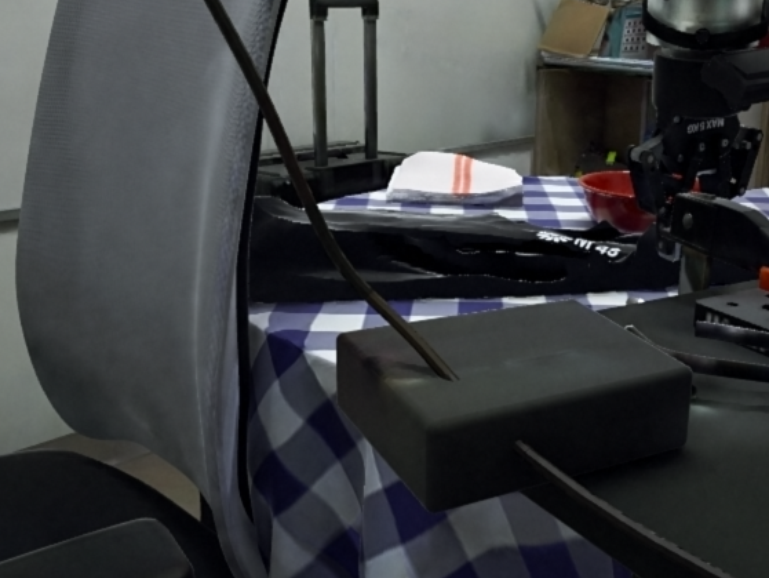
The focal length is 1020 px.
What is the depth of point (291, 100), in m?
2.311
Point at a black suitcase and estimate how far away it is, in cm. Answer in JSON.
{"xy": [335, 168], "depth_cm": 207.7}
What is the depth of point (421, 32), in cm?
257.8
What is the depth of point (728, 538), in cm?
28.0
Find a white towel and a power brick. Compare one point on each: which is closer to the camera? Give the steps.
White towel: at (441, 170), depth ≈ 140.2 cm
Power brick: at (448, 440), depth ≈ 27.8 cm
Comparison: 27.8 < 140.2
Closer to the camera: power brick
